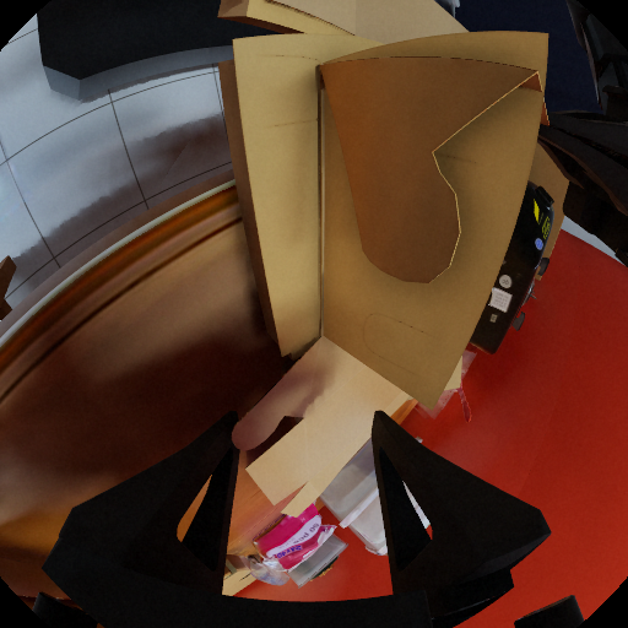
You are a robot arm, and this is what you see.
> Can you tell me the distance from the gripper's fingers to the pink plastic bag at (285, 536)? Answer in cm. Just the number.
29.1
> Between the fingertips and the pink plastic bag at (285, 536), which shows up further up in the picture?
the fingertips
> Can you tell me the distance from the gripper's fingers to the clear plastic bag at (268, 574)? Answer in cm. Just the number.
36.1
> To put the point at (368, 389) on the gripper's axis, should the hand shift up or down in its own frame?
down
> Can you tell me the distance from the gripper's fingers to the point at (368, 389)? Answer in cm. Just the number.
9.1
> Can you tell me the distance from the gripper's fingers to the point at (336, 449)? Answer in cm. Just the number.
12.7
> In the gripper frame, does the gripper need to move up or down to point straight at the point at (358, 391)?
down
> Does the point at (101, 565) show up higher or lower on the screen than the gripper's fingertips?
lower
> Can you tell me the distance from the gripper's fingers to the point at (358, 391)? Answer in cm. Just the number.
7.5
